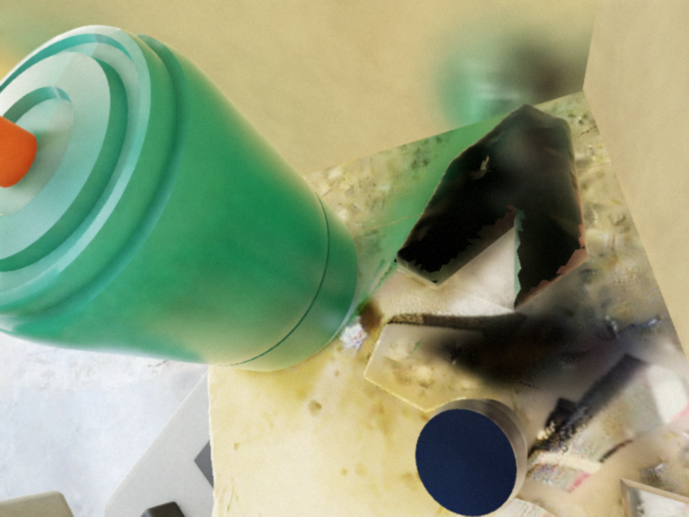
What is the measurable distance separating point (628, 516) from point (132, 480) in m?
1.04

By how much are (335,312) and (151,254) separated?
0.29 metres

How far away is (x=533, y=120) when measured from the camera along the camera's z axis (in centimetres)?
50.0

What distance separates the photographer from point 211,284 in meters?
0.33

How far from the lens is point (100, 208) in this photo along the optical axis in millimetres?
273

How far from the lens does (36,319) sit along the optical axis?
290mm

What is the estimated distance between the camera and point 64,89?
12.00 inches

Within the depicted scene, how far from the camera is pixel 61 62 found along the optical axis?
0.32 metres

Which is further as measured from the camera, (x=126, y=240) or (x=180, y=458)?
(x=180, y=458)

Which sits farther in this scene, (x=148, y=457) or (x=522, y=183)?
(x=148, y=457)

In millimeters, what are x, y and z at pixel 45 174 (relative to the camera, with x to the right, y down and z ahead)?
(-203, -57, 298)

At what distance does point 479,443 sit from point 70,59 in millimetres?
389

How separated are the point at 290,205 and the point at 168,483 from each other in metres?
0.89

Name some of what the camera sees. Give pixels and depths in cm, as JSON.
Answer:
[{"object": "green water jug", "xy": [144, 234], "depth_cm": 27.4}, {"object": "dark flask", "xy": [459, 446], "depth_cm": 29.1}]

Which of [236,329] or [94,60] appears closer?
[94,60]

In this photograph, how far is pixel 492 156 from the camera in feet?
1.65

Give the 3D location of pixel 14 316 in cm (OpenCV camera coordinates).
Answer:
(-22.1, 3.9, 29.4)

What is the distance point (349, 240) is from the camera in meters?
0.57
